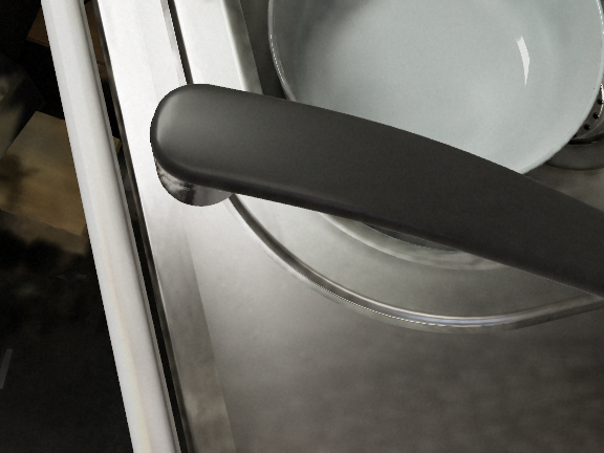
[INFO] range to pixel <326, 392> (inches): 12.6
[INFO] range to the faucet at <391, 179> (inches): 7.8
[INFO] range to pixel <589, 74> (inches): 17.8
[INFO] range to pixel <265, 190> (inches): 7.6
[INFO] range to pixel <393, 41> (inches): 19.7
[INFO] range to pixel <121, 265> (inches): 10.3
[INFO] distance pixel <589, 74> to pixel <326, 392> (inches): 9.5
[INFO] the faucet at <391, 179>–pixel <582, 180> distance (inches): 13.1
